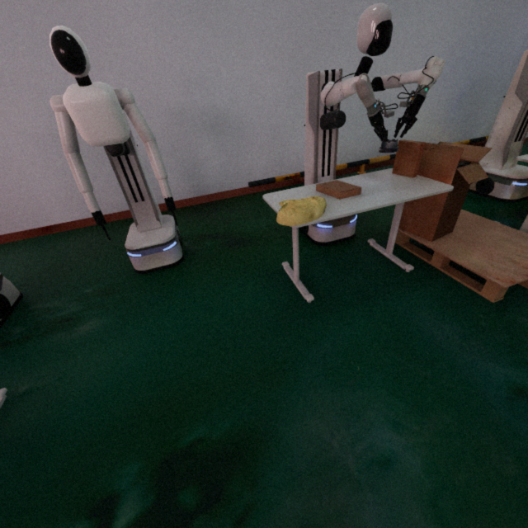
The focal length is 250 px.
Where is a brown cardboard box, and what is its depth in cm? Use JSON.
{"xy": [343, 188], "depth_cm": 171.2}
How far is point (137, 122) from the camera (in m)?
1.812
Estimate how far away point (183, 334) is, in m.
1.762
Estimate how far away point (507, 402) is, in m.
1.226
